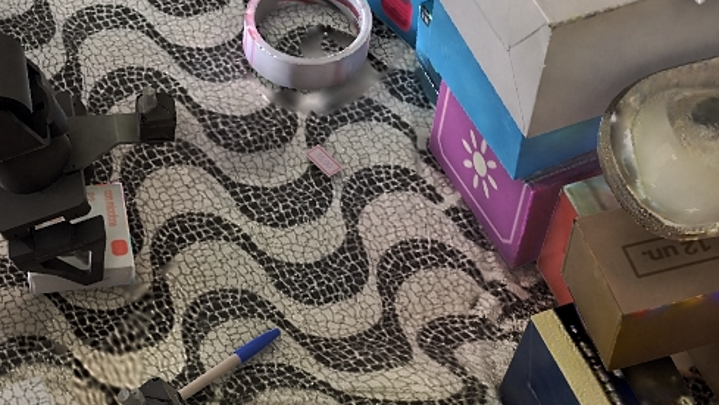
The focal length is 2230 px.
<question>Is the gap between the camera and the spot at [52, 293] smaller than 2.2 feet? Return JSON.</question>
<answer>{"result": false}</answer>
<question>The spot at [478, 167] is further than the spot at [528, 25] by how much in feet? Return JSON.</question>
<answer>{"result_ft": 0.7}</answer>
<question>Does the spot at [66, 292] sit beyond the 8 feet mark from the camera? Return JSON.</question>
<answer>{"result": false}</answer>
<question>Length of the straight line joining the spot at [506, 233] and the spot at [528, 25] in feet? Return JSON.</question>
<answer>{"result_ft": 0.8}</answer>
